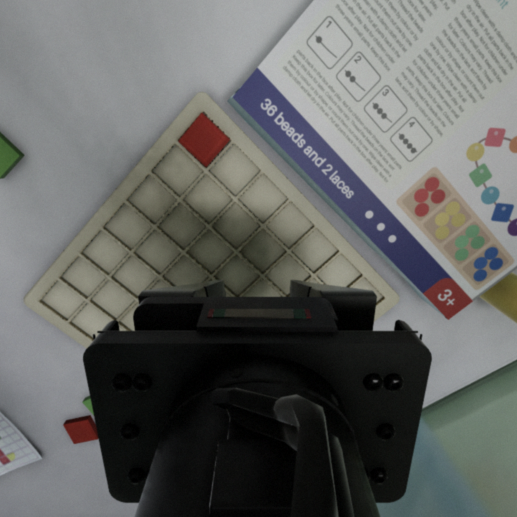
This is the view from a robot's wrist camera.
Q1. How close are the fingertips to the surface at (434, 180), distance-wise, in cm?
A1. 13.1 cm

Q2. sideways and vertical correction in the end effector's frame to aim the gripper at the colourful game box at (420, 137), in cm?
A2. right 9.8 cm, up 9.0 cm

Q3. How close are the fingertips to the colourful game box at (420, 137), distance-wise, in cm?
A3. 13.5 cm

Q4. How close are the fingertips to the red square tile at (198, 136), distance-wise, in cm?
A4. 10.9 cm

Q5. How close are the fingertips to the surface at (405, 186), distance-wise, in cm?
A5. 11.4 cm

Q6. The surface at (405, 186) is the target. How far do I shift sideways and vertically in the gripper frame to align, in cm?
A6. right 9.4 cm, up 6.1 cm

